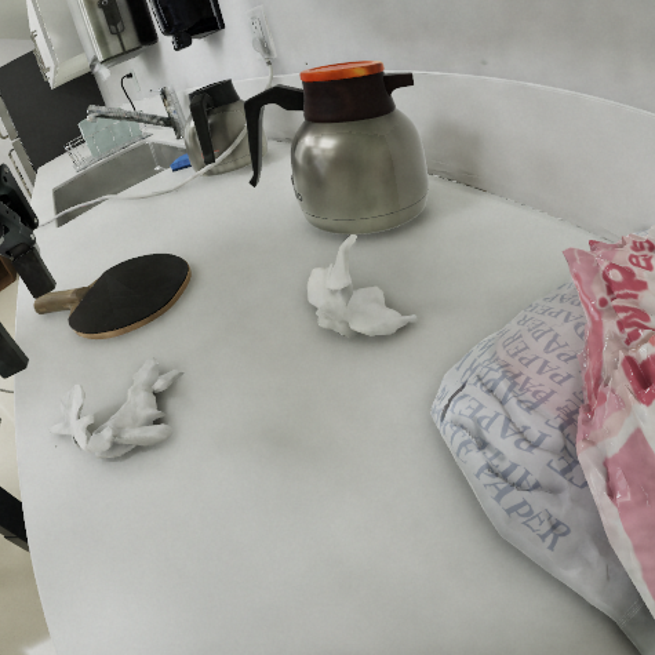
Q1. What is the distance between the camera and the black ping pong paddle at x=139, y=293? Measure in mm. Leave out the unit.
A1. 431

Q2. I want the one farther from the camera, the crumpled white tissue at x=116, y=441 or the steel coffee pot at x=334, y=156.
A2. steel coffee pot

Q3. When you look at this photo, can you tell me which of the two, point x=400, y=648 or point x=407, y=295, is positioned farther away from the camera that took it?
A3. point x=407, y=295

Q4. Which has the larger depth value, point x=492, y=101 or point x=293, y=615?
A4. point x=492, y=101

